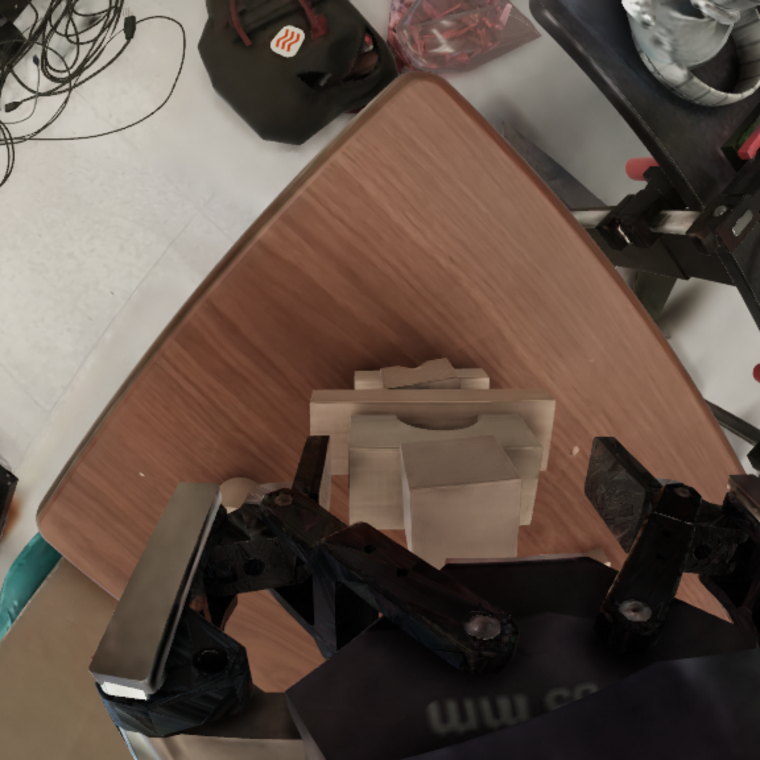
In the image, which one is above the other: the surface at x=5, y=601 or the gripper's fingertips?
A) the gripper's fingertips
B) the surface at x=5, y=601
A)
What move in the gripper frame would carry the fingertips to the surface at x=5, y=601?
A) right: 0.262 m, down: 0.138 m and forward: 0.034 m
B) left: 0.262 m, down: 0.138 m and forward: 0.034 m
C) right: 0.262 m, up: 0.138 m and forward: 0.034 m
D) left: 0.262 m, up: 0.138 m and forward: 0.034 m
B)
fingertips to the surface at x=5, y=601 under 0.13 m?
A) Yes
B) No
B)
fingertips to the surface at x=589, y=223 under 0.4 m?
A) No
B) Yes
B)
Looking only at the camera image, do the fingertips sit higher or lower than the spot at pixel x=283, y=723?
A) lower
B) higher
B)
